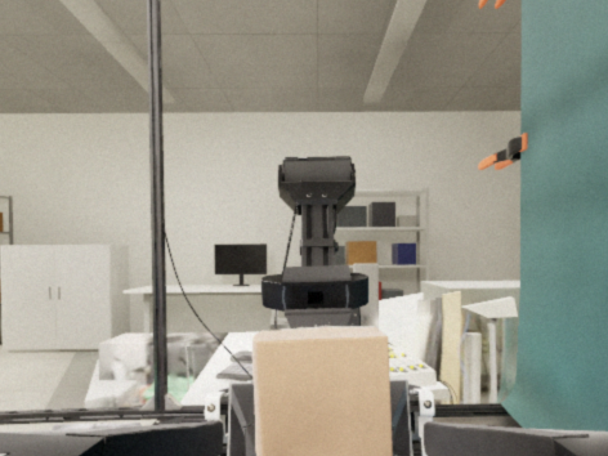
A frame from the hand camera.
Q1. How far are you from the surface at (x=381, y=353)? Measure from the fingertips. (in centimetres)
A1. 4.2 cm

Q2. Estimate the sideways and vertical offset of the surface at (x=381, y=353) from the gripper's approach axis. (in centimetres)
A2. 2.5 cm right / 2.3 cm up

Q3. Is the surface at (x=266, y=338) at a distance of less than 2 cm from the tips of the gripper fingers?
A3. no

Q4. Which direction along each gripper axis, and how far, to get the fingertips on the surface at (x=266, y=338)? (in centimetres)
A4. 2.6 cm left / 2.8 cm up / 3.5 cm forward

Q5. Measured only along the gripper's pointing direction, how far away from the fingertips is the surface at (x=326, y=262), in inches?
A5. 12.9 in

